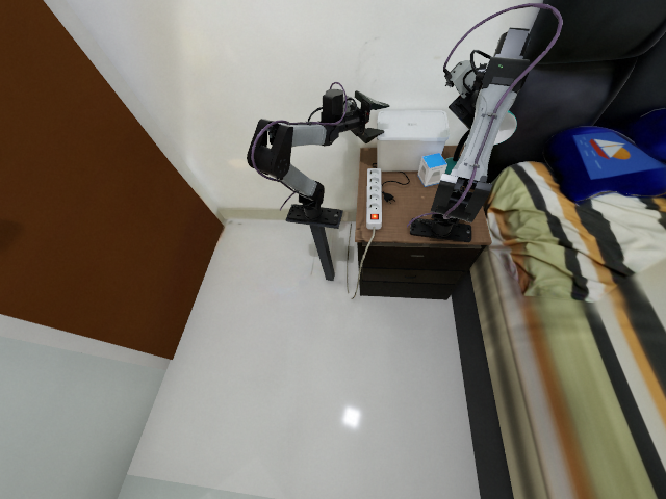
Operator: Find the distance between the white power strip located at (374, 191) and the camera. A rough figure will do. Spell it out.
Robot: one hundred two centimetres
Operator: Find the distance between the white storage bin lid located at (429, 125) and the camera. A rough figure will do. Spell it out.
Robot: ninety-seven centimetres
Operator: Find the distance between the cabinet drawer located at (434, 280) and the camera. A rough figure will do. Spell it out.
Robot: one hundred sixteen centimetres
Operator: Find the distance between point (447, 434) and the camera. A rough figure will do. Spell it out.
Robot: one hundred six centimetres
